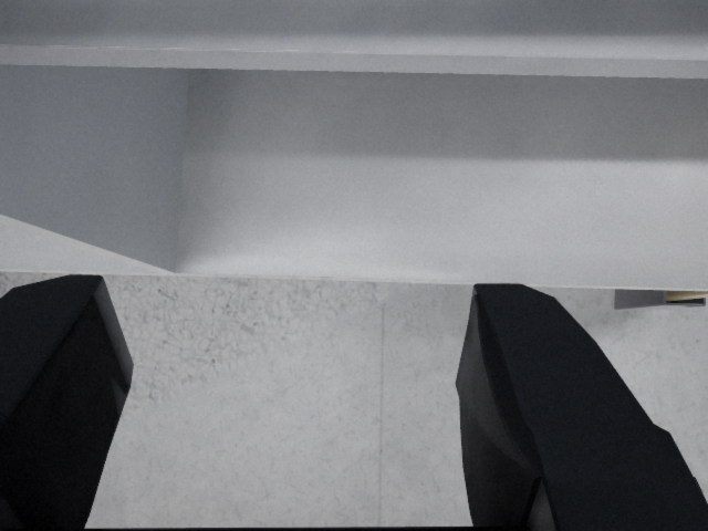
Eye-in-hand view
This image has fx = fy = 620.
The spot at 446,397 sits 351 millimetres from the gripper's fingertips.
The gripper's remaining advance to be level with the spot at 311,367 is 213 millimetres.
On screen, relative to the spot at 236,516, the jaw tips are higher.
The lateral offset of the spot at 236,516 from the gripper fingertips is 71 millimetres left.
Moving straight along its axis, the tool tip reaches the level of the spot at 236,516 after 141 millimetres.
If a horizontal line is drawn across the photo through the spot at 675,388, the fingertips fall above it.
